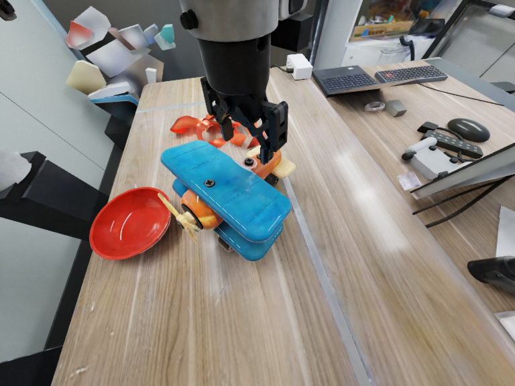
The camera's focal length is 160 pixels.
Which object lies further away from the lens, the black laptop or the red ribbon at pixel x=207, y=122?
the black laptop
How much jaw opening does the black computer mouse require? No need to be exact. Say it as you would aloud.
six centimetres
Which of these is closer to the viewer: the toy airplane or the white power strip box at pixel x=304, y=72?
the toy airplane
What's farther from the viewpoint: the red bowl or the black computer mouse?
the black computer mouse
